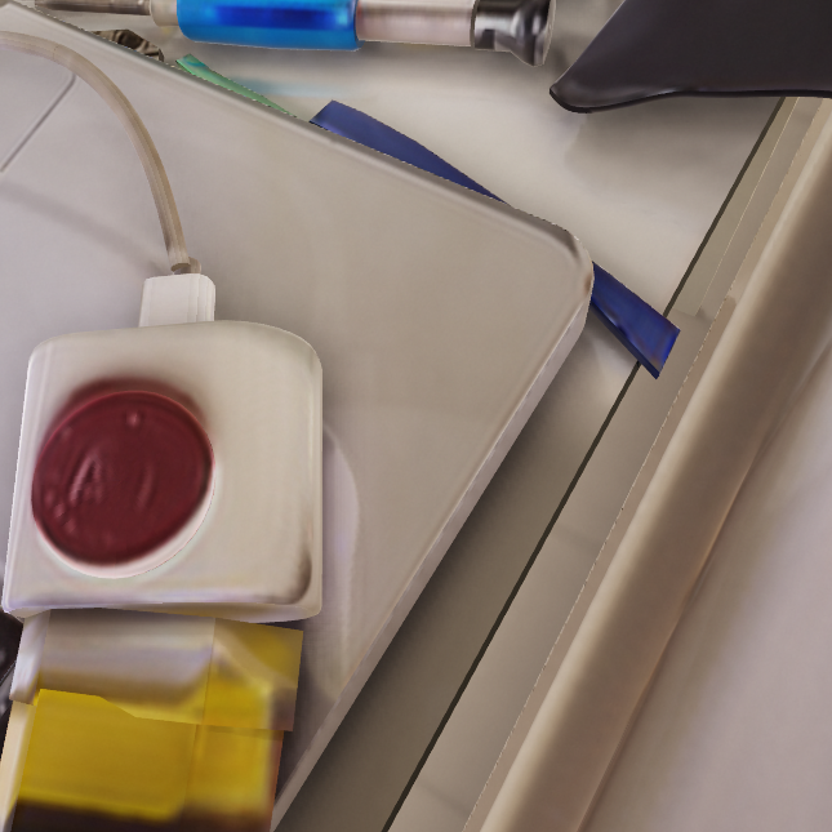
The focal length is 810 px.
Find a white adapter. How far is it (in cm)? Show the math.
Position in the image: (219, 494)
Edge pixels: (16, 466), (322, 473)
Span in pixels = sqrt((322 - 16)**2 + (473 - 466)**2) = 306 px
Real span ~ 4.0 cm
Distance = focal length * real span / span in pixels = 810 * 4.0 / 306 = 10.6 cm
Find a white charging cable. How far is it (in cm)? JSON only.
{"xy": [163, 303], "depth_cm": 11.7}
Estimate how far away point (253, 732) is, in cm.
9.9
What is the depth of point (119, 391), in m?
0.10
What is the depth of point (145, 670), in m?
0.10
